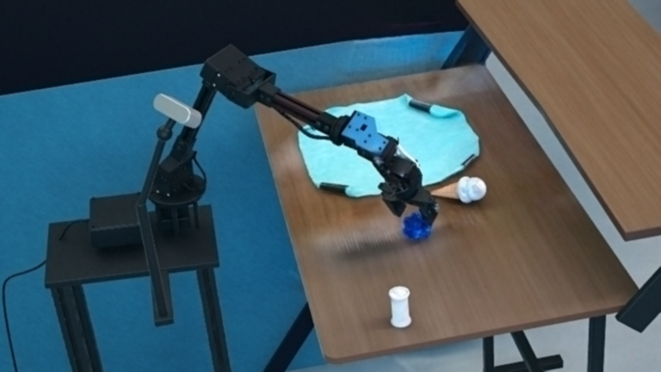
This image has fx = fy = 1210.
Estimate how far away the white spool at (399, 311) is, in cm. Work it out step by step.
Actual size ≈ 5.8 cm
Edge pixels: (398, 286), (401, 327)
Size in the image = √((401 - 398)² + (327 - 286)²) = 41 px
Depth = focal length × actual size / size in the image = 1210 × 5.8 / 41 = 171.2 cm
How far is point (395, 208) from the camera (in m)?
1.897
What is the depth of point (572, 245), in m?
1.871
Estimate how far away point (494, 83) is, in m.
2.334
